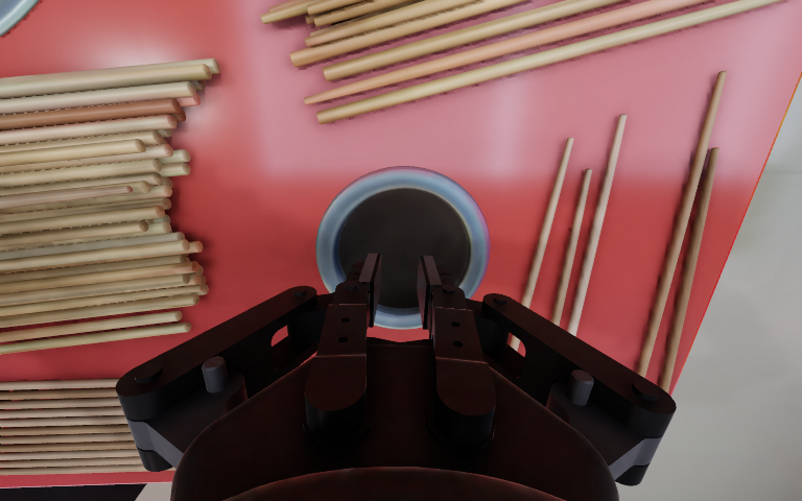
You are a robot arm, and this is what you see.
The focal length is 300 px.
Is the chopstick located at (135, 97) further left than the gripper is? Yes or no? Yes
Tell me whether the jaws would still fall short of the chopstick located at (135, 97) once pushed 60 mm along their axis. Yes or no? No
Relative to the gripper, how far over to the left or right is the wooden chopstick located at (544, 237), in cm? Close to 10.1 cm to the right.
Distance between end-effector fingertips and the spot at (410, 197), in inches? It measures 2.8 in.
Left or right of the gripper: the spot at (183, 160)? My answer: left.
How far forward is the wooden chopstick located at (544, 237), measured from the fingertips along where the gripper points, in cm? Estimated 5.7 cm.
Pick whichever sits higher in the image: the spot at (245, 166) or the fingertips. In the image, the spot at (245, 166) appears higher than the fingertips.
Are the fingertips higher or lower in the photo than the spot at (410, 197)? In the photo, the fingertips appear lower than the spot at (410, 197).
